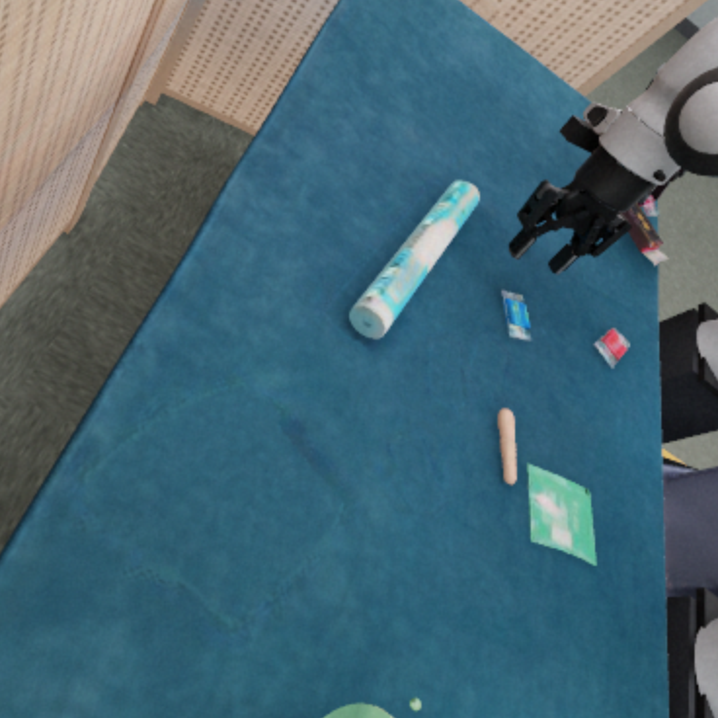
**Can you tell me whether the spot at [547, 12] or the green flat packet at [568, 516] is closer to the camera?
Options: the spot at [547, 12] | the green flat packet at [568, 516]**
the green flat packet at [568, 516]

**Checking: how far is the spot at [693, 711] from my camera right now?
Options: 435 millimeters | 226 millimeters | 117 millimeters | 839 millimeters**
839 millimeters

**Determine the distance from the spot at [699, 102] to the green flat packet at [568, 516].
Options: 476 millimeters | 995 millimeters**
476 millimeters

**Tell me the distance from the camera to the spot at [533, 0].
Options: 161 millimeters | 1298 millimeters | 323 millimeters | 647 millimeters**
1298 millimeters

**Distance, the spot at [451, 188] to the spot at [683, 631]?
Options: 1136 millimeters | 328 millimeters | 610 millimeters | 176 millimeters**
610 millimeters

